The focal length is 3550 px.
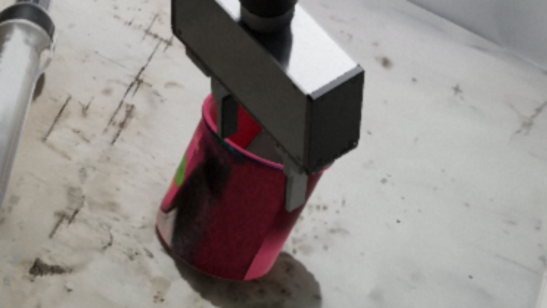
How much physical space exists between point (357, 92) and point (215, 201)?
28.1 centimetres

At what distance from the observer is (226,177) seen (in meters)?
2.557

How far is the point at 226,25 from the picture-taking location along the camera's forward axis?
2339mm

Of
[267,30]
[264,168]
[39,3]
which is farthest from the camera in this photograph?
[39,3]

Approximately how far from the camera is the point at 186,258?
8.523ft

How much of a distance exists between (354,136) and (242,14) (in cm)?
11.4

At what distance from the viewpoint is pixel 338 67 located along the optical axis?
2.302 m

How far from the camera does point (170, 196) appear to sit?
2.604 m

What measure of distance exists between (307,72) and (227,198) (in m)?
0.284

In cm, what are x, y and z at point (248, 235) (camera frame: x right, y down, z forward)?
(-1.8, 5.9, 258.1)

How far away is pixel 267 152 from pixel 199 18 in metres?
0.260

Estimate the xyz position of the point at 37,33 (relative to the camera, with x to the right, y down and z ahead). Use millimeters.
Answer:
(-177, -91, 2672)

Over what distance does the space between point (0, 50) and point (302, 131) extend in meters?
0.403

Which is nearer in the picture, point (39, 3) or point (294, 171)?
point (294, 171)

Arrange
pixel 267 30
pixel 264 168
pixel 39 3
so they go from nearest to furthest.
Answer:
pixel 267 30
pixel 264 168
pixel 39 3

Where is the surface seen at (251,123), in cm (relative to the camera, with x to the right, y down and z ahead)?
(-1.6, -2.3, 263.0)

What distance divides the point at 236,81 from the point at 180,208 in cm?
24.1

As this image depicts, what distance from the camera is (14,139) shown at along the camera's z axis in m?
2.558

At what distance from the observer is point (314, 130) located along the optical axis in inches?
91.08

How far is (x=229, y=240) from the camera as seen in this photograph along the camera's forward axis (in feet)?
8.473

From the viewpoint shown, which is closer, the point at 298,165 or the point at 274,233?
the point at 298,165

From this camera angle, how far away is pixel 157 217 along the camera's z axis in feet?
8.610

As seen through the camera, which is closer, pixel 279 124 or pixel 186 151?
pixel 279 124
